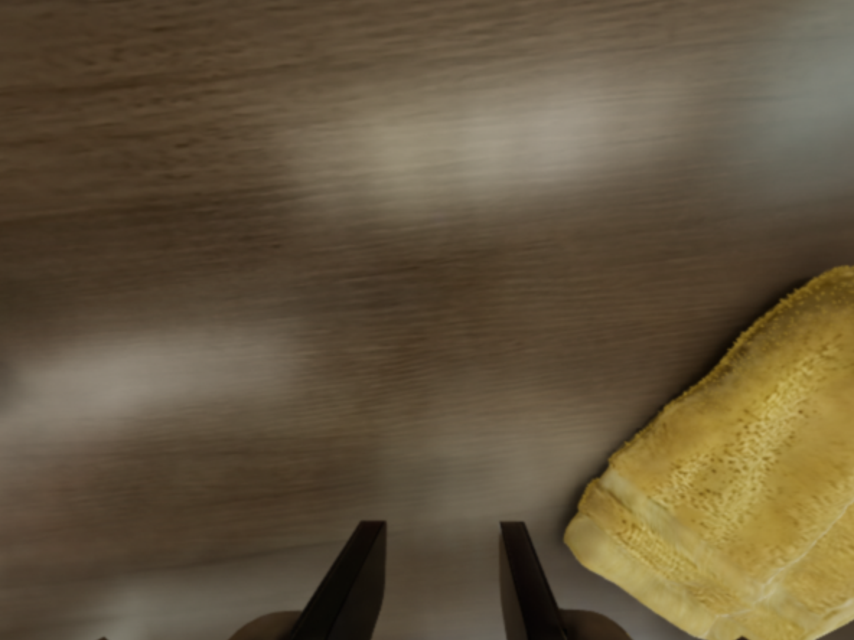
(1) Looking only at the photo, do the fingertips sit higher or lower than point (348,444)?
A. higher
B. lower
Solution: B
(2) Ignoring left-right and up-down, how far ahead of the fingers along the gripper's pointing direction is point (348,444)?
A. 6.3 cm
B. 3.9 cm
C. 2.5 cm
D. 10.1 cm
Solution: A
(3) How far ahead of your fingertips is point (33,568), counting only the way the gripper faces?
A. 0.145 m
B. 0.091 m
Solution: B
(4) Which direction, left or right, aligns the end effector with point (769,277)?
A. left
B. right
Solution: B
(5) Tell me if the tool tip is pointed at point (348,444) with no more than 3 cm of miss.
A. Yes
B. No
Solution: B
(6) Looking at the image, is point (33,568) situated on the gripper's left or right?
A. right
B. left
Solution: B
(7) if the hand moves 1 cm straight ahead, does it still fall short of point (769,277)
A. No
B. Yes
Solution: B
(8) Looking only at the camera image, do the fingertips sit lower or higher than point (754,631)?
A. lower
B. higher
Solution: B
